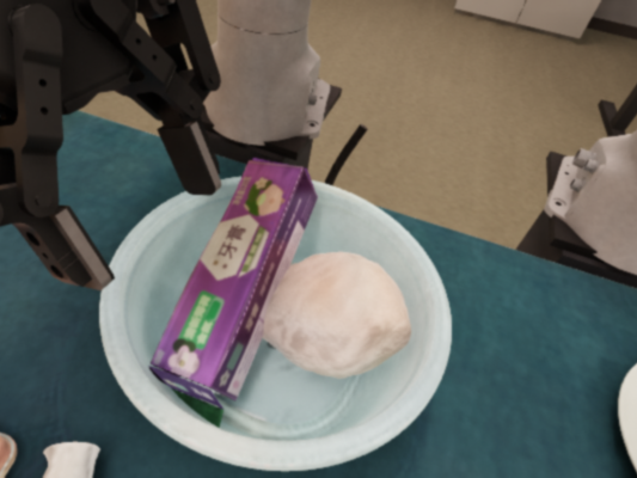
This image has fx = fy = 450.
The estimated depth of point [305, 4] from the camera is 513 mm.
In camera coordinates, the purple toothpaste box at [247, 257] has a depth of 340 mm.
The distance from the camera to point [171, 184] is 526 mm.
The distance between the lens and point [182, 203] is 386 mm.
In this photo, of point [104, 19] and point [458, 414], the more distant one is point [458, 414].
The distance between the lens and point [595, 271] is 551 mm.
